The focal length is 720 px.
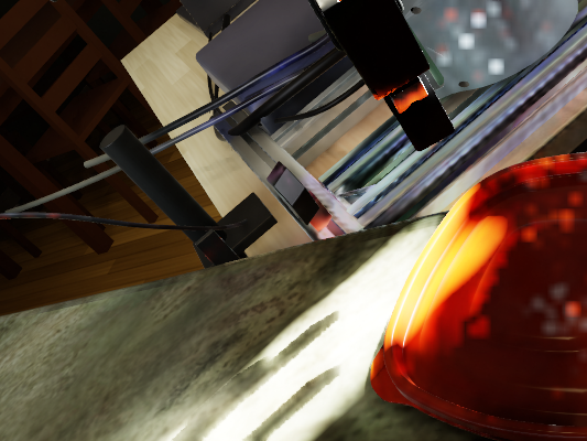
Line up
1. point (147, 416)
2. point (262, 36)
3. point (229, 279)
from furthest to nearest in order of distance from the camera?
1. point (262, 36)
2. point (229, 279)
3. point (147, 416)

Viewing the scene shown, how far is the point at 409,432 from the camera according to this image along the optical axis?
0.327 metres

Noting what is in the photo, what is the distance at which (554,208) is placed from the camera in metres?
0.360

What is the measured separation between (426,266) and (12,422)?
1.150 ft

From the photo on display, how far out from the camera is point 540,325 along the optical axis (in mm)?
314

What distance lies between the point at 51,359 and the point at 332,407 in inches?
11.97

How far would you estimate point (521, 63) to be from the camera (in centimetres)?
59.9

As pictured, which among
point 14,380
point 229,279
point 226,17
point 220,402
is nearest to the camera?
point 220,402

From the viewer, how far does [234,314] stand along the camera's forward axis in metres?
0.473

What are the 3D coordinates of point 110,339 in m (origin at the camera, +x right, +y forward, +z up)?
(-0.138, 0.547, -0.089)

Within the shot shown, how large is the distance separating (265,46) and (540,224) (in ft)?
2.076

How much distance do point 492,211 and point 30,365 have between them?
404 mm

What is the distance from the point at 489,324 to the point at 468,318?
0.014 m

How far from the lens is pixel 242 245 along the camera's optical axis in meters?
0.739

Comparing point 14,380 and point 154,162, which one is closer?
point 14,380

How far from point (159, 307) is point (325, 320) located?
0.559 ft

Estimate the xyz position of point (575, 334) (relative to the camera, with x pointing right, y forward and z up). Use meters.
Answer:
(0.118, 0.301, -0.048)

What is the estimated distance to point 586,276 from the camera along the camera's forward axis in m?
0.318

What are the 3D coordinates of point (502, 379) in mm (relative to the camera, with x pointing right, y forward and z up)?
(90, 309, -68)

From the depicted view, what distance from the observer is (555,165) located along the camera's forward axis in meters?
0.377

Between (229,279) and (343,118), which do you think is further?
(343,118)

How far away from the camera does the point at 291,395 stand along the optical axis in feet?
1.275

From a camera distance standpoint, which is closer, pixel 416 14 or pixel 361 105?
pixel 416 14
